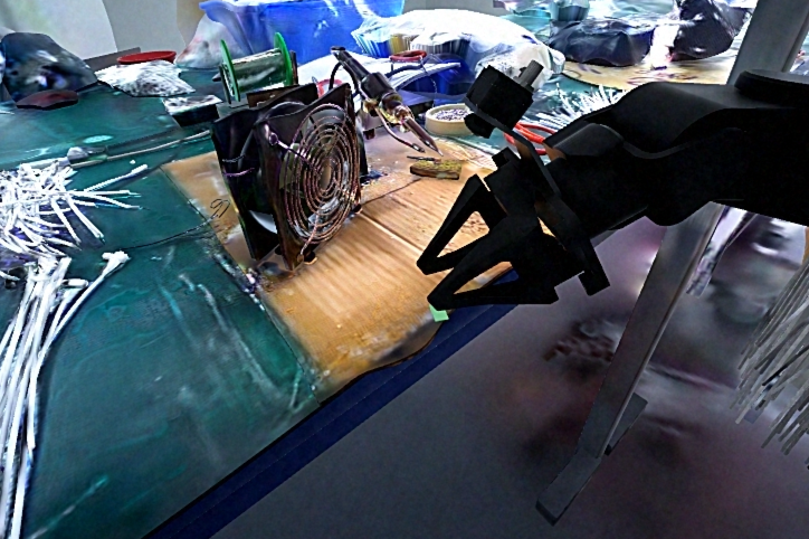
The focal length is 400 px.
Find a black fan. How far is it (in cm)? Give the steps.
Pixel: (288, 180)
Opposite edges: (274, 96), (325, 240)
Apparent size = √((325 − 274)² + (240 − 96)²) = 153 px
True size ≈ 13.2 cm
Depth = focal length × true size ÷ apparent size = 400 × 13.2 ÷ 153 = 34.5 cm
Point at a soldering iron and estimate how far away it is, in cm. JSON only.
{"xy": [381, 100], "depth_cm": 37.3}
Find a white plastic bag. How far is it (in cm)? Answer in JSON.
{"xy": [407, 31], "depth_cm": 80.6}
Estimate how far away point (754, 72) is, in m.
0.24
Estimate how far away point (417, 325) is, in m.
0.28
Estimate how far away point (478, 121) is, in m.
0.21
